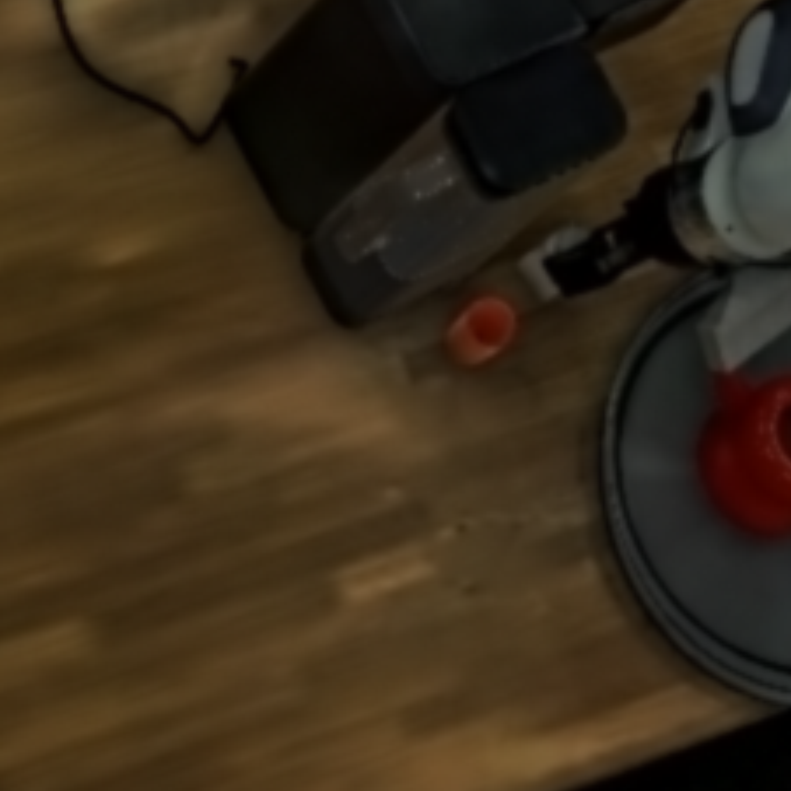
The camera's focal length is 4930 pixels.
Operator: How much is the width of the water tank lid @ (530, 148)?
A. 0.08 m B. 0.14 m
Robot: A
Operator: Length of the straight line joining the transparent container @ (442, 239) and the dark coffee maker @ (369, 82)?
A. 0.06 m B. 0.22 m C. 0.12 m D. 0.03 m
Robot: C
